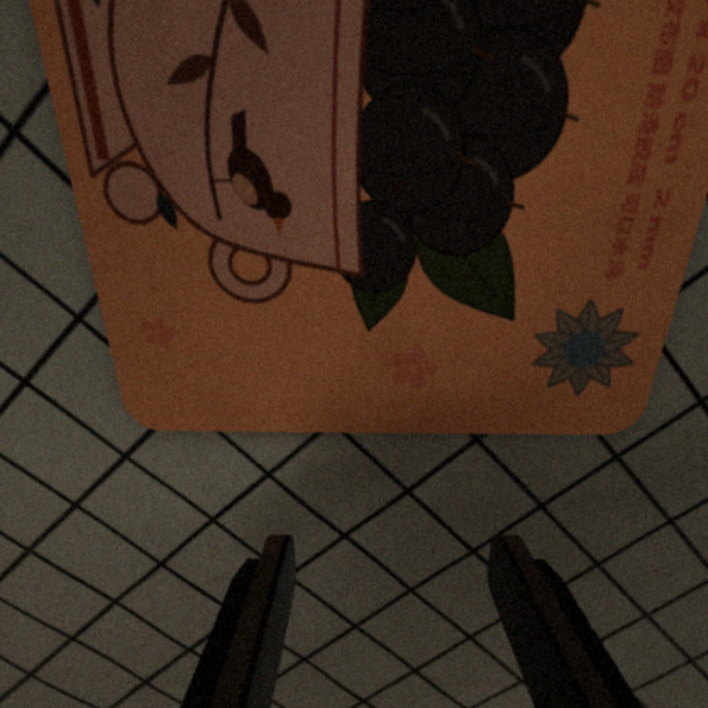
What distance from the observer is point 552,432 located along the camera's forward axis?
115 mm

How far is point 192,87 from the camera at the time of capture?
0.248 ft

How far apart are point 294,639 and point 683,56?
285mm

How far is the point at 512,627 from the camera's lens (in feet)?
0.27

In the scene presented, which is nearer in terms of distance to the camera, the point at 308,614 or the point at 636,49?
the point at 636,49

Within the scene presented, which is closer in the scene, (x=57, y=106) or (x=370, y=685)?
(x=57, y=106)

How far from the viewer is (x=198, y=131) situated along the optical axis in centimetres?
8.0

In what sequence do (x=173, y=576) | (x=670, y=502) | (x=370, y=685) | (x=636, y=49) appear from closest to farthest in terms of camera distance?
(x=636, y=49)
(x=670, y=502)
(x=173, y=576)
(x=370, y=685)

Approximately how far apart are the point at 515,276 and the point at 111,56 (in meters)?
0.14

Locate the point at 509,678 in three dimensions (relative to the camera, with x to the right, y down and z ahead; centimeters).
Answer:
(8.8, 17.5, 17.7)

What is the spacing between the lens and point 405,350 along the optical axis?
10.4 centimetres

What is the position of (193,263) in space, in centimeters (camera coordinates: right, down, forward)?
(-5.5, -3.4, 9.5)

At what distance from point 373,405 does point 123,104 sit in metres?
0.13

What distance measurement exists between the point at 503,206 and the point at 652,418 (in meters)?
0.11

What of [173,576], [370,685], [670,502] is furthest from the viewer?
[370,685]

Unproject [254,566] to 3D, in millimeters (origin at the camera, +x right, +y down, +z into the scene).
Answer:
(-27, 56, 87)

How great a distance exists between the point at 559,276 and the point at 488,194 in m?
0.04

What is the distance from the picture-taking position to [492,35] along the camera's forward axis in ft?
0.22

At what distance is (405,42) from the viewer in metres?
0.07

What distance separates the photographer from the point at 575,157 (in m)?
0.08

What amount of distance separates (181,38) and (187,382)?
0.11 m

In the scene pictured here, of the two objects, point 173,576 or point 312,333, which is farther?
point 173,576

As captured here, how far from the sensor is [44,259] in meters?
0.10
